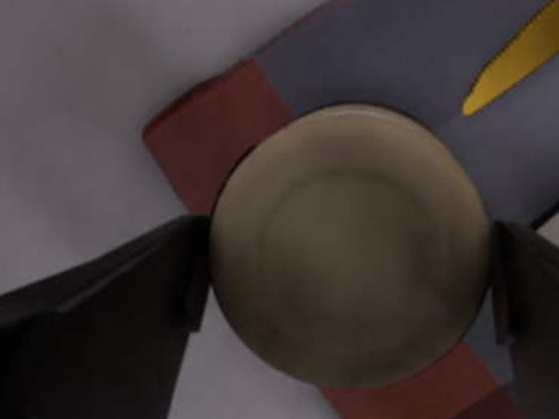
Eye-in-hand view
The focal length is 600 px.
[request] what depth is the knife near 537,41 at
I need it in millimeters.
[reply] Depth: 214 millimeters.
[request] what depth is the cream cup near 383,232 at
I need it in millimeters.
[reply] Depth: 139 millimeters.
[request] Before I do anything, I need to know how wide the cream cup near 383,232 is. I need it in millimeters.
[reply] About 66 millimeters across.
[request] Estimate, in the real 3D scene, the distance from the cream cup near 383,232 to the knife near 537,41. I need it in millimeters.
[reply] approx 117 millimeters
